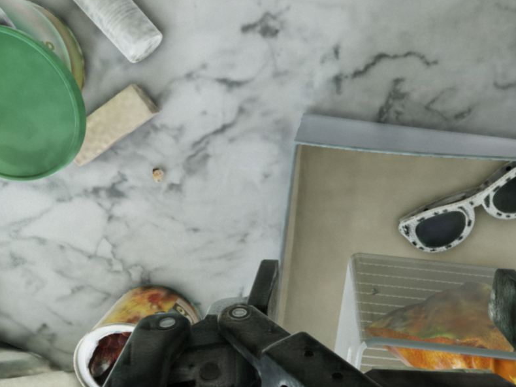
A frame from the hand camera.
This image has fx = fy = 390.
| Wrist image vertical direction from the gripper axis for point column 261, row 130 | up |
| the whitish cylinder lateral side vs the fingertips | left |
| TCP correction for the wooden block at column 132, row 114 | left: 16.3 cm, up: 5.9 cm |
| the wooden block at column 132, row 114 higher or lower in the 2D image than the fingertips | higher |
